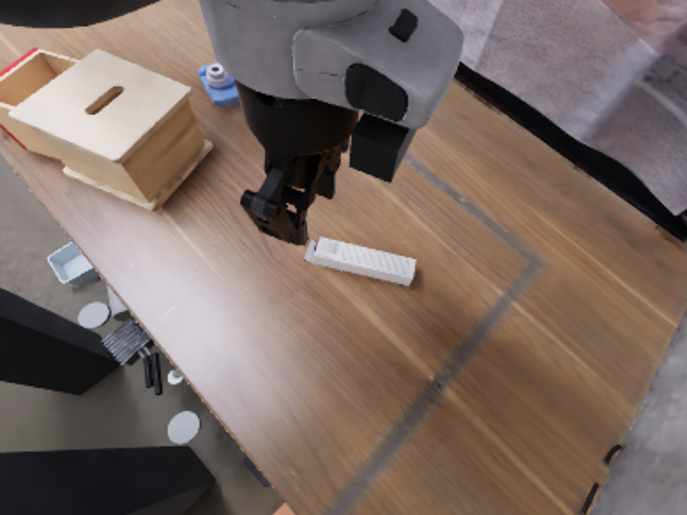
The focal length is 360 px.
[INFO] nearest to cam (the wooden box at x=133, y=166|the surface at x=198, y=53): wooden box at x=133, y=166
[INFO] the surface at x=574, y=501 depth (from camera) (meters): 0.40
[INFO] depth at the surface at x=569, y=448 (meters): 0.43
